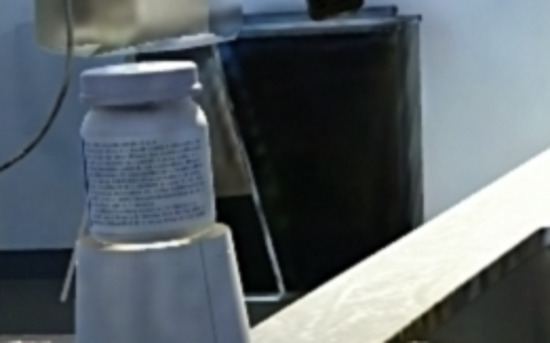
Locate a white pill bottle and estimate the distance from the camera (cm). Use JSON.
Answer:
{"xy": [159, 192], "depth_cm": 80.0}

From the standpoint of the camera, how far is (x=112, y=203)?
803mm

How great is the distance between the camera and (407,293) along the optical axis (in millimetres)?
1228

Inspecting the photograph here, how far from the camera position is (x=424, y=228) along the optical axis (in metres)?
1.45

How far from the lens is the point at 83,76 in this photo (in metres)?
0.81

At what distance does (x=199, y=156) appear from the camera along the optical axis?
80.9 centimetres

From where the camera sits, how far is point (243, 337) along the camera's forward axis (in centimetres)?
81.6

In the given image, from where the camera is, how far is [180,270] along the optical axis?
0.80 m
